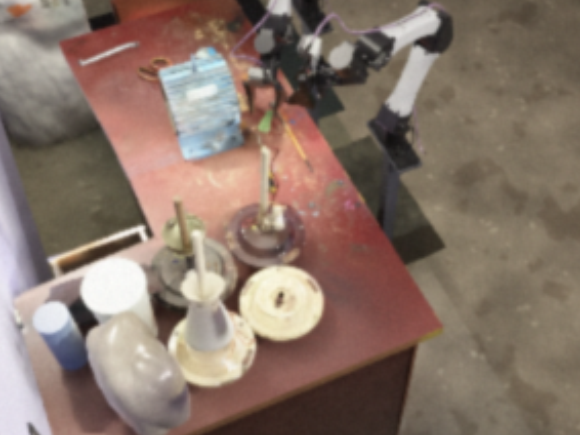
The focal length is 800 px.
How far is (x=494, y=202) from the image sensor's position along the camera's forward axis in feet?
11.458

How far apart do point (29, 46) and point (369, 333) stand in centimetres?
205.4

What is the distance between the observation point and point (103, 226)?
3494 mm

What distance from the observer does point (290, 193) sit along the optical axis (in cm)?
225.1

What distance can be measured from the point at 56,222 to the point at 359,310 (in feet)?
6.285

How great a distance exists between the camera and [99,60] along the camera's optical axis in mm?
2580

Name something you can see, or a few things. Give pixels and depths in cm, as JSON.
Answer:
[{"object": "cream round disc", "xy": [300, 302], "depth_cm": 196.1}, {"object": "blue electric motor housing", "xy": [199, 107], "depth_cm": 221.3}]

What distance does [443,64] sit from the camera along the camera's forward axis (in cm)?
398.0

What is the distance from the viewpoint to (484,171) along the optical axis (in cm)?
359.1

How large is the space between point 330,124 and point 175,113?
1665 millimetres

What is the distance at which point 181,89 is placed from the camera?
2191mm

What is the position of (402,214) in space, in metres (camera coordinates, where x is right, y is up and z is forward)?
(0.490, 0.013, 3.467)

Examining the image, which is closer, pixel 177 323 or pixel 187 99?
pixel 177 323

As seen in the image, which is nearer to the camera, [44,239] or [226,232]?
[226,232]

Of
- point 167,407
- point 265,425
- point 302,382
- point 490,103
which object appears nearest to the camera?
point 167,407

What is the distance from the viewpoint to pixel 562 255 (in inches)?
130.86

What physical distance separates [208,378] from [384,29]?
0.931m

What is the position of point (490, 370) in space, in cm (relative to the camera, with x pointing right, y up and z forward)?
(77.0, -58.5, 304.3)
